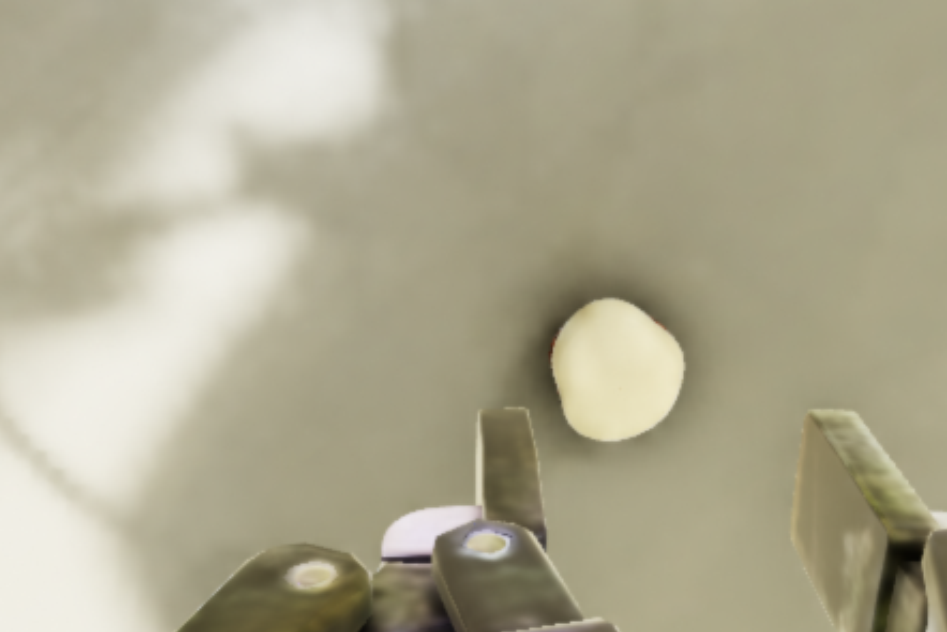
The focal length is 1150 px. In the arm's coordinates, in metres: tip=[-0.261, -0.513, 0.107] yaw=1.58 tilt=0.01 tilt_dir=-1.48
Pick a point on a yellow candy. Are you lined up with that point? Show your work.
Yellow candy: at (605, 348)
Spot straight below the gripper: (631, 390)
Offset right in the picture ≈ -0.005 m
Offset up in the picture ≈ 0.008 m
Picture right, in the arm's axes = (cos(yaw), sin(yaw)) = (cos(1.58), sin(1.58)) = (-0.009, 1.000)
Picture up, in the arm's axes = (-sin(yaw), cos(yaw)) = (-1.000, -0.009)
Move = offset right × picture right + offset up × picture up = -0.005 × (-0.009, 1.000) + 0.008 × (-1.000, -0.009) = (-0.008, -0.005) m
Target = tip + move = (-0.261, -0.513) + (-0.008, -0.005) = (-0.269, -0.518) m
Distance to move = √((-0.008)² + (-0.005)²) = 0.009 m
Lined up (within 0.02 m)? 0.009 < 0.02, so yes
